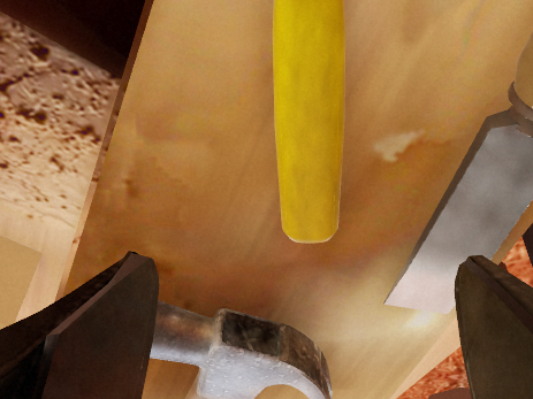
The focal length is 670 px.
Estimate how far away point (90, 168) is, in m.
0.505
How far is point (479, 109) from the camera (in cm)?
24.6
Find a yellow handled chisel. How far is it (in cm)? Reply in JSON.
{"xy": [309, 2], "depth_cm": 20.0}
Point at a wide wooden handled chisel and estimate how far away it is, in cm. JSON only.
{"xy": [501, 170], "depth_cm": 24.4}
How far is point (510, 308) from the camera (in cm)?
10.8
